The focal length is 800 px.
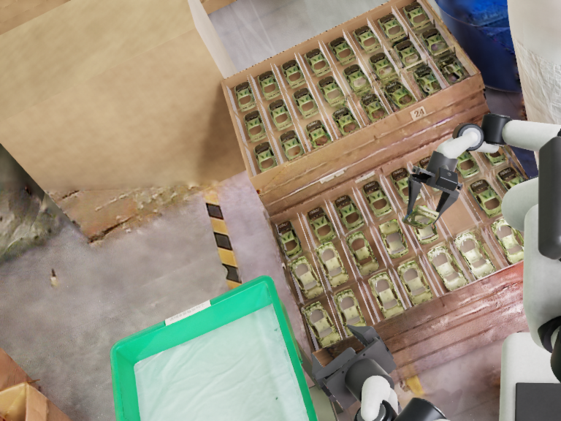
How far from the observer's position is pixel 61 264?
2.738 meters

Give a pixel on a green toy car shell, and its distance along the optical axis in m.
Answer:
(392, 229), 2.037 m

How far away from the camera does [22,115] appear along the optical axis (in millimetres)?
2340

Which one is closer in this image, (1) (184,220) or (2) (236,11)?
(1) (184,220)

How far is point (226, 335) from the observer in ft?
5.410

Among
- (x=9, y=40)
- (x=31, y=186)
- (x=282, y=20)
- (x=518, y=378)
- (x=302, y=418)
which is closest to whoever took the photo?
(x=302, y=418)

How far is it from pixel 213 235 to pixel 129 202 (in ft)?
1.075

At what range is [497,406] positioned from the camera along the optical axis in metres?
1.885

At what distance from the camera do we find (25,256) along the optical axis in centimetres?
283.0

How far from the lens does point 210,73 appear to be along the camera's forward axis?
2.392 metres

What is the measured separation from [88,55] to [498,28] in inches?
47.00

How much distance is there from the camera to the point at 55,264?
2.749 meters

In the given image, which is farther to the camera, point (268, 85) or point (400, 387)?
point (268, 85)

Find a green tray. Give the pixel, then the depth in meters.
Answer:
(245, 298), 1.627 meters

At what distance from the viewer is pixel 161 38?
230.0 cm

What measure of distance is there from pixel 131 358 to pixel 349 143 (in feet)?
2.645

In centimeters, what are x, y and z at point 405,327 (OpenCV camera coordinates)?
(29.2, 27.5, 187.8)

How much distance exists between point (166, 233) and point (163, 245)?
1.87 inches

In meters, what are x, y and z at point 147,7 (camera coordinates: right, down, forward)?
(-0.403, -0.616, 2.432)
